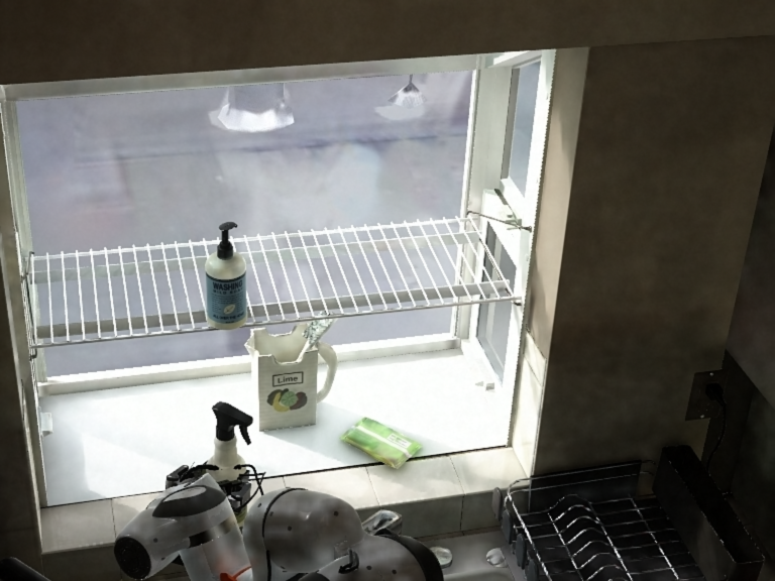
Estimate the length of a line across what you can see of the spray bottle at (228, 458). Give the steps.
Real span ≈ 5.6 cm
Edges: (209, 458), (243, 458)
Span in the image = 243 - 209 = 34 px
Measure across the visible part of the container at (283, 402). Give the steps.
Real span ≈ 18.1 cm
Edges: (288, 333), (300, 427)
Span in the image = sqrt((300 - 288)^2 + (427 - 333)^2) = 95 px
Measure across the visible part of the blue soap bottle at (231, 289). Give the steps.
Real span ≈ 6.6 cm
Edges: (206, 291), (246, 289)
Span in the image = sqrt((246 - 206)^2 + (291 - 289)^2) = 40 px
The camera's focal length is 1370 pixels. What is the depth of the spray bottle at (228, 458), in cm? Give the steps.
Distance = focal length * real span / span in the image = 1370 * 5.6 / 34 = 225.6 cm
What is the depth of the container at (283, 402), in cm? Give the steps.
Distance = focal length * real span / span in the image = 1370 * 18.1 / 95 = 261.0 cm
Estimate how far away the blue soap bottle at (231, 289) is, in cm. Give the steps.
Distance = focal length * real span / span in the image = 1370 * 6.6 / 40 = 226.1 cm
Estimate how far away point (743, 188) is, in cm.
222.0
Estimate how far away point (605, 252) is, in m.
2.225
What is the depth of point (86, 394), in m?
2.638
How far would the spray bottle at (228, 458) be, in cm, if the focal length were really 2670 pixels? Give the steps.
Distance = focal length * real span / span in the image = 2670 * 5.6 / 34 = 439.8 cm
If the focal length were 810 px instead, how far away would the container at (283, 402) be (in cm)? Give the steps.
Distance = focal length * real span / span in the image = 810 * 18.1 / 95 = 154.3 cm
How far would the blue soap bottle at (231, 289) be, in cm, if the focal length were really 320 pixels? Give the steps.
Distance = focal length * real span / span in the image = 320 * 6.6 / 40 = 52.8 cm
